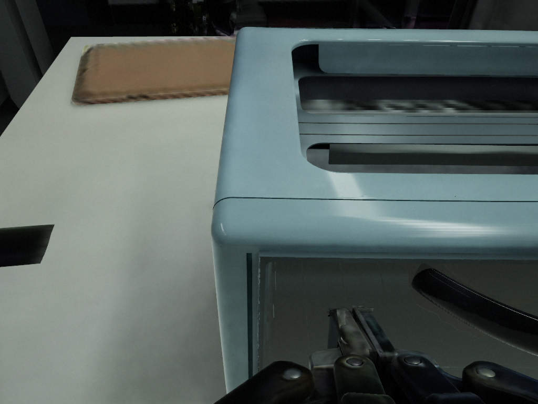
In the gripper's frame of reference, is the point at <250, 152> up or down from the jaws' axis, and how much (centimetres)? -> That's 7.0 cm up, gripper frame.
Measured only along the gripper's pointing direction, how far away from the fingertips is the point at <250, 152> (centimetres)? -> Around 1.6 cm to go.
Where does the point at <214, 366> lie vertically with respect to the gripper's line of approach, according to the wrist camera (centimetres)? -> Target offset 9.2 cm down.
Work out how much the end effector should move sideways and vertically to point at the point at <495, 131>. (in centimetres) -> Needs 8.9 cm to the right and 7.9 cm up to point at the point at <495, 131>.
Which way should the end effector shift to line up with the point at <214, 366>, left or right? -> Left.
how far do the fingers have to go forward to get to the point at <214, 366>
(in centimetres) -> 14.1 cm or so.
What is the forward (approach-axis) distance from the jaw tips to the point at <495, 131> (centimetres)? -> Roughly 7.1 cm.
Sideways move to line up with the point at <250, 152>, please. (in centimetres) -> Probably 3.9 cm to the left.
